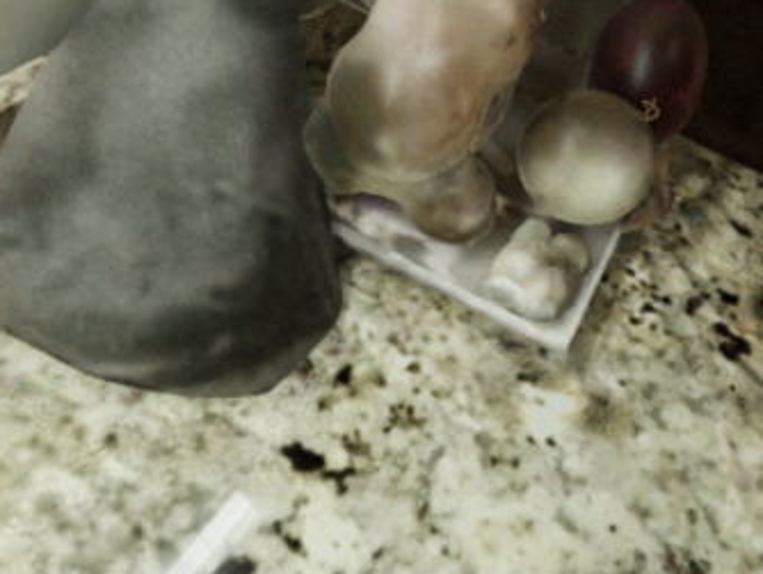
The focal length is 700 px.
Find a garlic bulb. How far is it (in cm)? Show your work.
Pixel: (544, 280)
Opposite edges: (504, 244), (568, 292)
Size in pixels = √((568 − 504)² + (292 − 244)²) = 80 px
Actual size ≈ 4.4 cm
Distance = focal length × actual size / size in pixels = 700 × 4.4 / 80 = 38.5 cm
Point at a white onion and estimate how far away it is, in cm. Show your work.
Pixel: (581, 179)
Opposite edges: (519, 146), (666, 170)
Size in pixels = √((666 − 519)² + (170 − 146)²) = 149 px
Actual size ≈ 8.6 cm
Distance = focal length × actual size / size in pixels = 700 × 8.6 / 149 = 40.4 cm
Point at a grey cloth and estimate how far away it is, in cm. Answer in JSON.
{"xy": [186, 62], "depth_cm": 36.0}
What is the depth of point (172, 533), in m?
0.317
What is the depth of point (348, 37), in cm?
58.8
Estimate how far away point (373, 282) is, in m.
0.424
